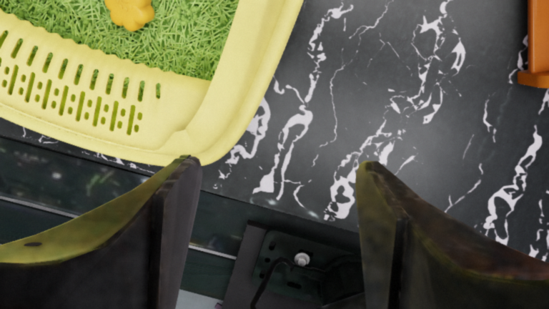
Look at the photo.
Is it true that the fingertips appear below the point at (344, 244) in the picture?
nope
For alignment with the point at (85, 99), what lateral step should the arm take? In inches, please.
left: 6.1 inches
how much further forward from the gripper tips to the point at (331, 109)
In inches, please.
roughly 7.7 inches
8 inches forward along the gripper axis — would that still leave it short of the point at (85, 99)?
nope
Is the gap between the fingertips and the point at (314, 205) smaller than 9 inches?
nope
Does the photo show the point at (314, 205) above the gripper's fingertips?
nope
